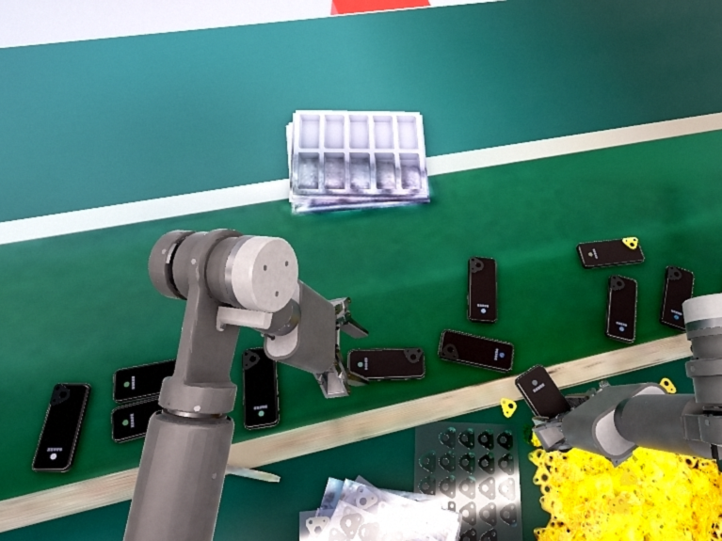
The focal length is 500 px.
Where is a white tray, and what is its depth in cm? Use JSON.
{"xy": [387, 159], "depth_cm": 88.0}
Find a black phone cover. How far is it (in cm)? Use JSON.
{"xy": [259, 374], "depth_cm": 71.7}
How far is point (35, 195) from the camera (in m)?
0.809
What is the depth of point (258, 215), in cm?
83.3
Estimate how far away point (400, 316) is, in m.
0.783
